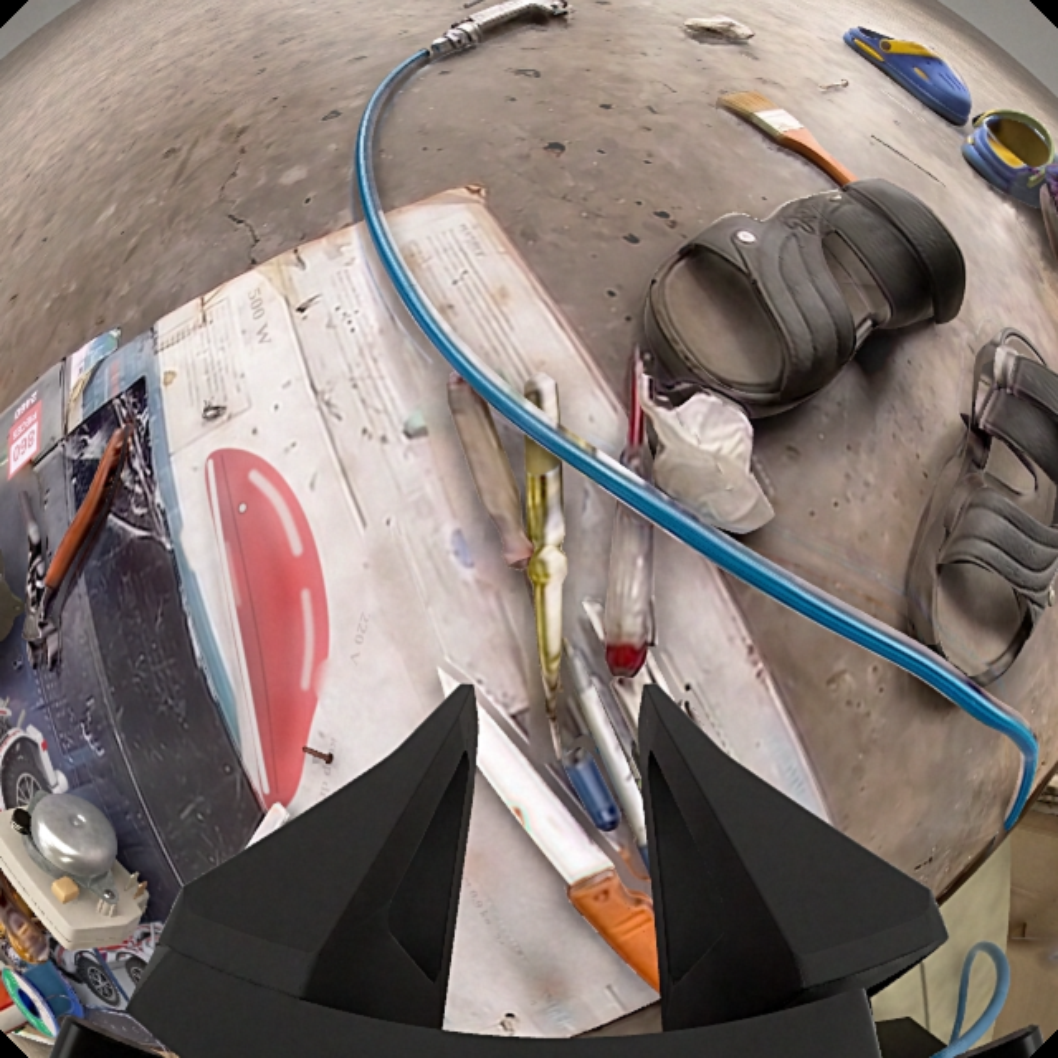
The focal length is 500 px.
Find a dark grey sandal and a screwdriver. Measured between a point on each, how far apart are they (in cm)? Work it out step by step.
Dark grey sandal: at (890, 248), depth ≈ 15.3 cm
Screwdriver: at (503, 486), depth ≈ 17.7 cm
Difference in the image plane ≈ 19.6 cm
Depth difference = 17.7 - 15.3 = 2.4 cm
Distance = √(difference in the image plane² + depth difference²) = √(19.6² + 2.4²) = 19.7 cm
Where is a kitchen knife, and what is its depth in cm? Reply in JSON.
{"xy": [571, 853], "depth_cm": 15.5}
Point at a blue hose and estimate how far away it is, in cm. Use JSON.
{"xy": [405, 285], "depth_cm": 19.8}
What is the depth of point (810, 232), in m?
0.17
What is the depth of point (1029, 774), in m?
0.14
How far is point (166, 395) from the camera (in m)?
0.20
